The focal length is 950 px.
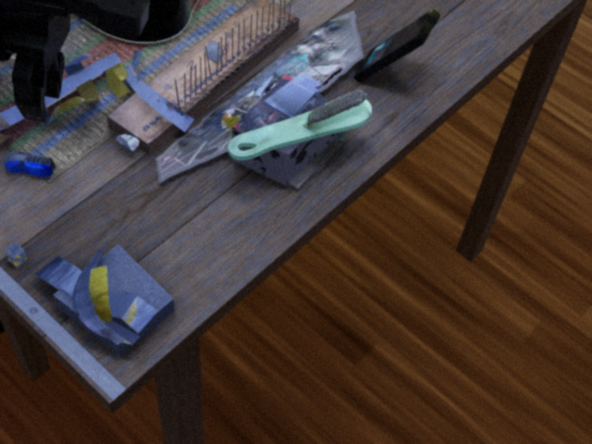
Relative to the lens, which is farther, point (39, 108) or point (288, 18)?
point (288, 18)

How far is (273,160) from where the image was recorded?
1140 millimetres

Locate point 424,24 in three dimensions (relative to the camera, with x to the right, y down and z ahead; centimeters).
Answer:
(15.8, -24.4, 116.9)

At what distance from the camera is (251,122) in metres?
1.140

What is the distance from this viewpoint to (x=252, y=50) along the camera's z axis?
127.2 centimetres

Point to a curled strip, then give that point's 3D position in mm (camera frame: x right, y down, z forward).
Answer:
(100,317), at (-208, 102, 1008)

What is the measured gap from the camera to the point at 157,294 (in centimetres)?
105.0

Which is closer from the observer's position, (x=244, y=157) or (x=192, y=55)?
(x=244, y=157)

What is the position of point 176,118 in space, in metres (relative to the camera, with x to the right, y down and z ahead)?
(-0.151, -0.130, 1.193)

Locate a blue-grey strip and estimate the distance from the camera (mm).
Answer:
[158, 101], 1204 mm

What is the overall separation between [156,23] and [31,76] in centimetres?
24.4

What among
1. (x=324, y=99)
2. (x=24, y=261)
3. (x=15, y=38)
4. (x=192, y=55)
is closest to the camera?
(x=15, y=38)

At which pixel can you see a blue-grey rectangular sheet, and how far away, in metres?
(285, 104), 1.155 metres

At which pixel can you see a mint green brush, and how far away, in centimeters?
(345, 113), 114.7 centimeters

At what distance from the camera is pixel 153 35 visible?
127.9 cm

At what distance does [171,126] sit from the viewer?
1.193m

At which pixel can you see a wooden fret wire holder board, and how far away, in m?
(261,24), 1.300 m

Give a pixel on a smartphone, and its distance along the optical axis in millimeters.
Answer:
[412,39], 1163 millimeters

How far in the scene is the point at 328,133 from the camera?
1.135 meters

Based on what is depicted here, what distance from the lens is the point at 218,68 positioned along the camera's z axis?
1.250 metres

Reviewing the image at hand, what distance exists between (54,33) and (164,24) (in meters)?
0.256

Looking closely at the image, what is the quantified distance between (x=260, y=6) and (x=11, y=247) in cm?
49.0

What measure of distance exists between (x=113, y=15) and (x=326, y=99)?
298 mm
